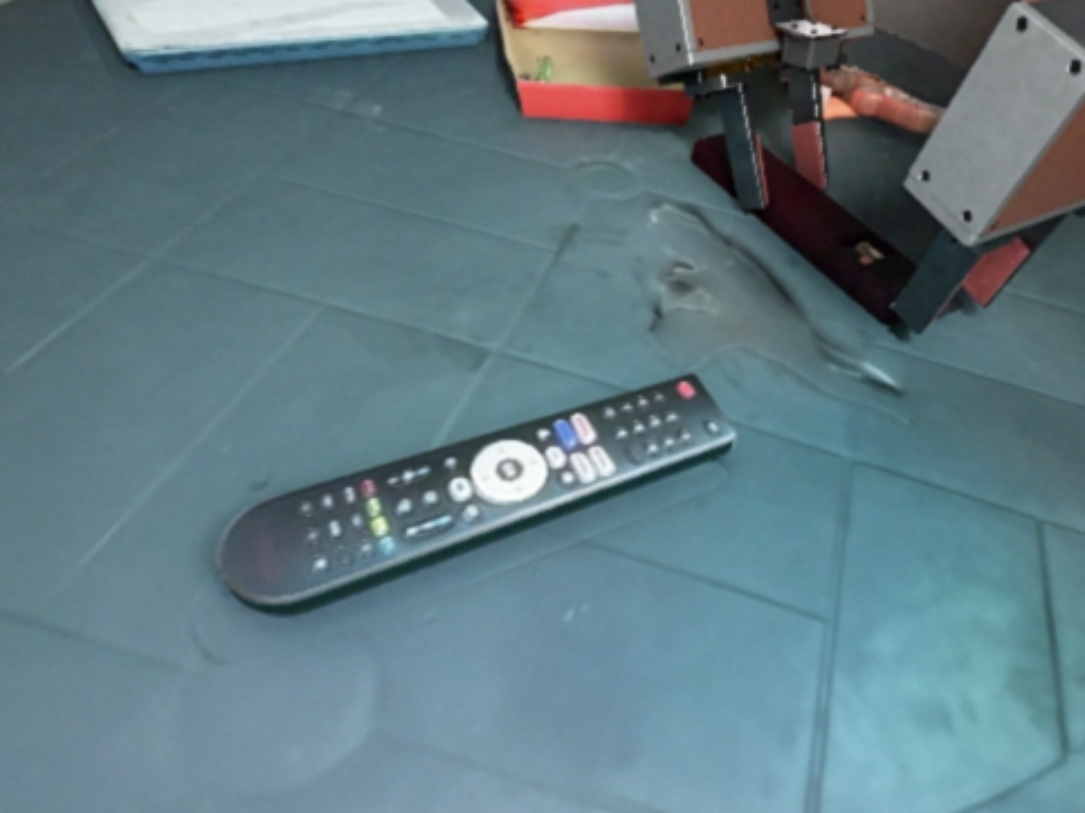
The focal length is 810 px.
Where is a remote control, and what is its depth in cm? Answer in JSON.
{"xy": [304, 576], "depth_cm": 29.3}
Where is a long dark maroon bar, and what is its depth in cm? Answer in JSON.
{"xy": [787, 214], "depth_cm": 50.8}
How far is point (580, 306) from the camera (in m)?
0.449
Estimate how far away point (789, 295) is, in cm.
48.1
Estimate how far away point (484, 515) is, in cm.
32.2
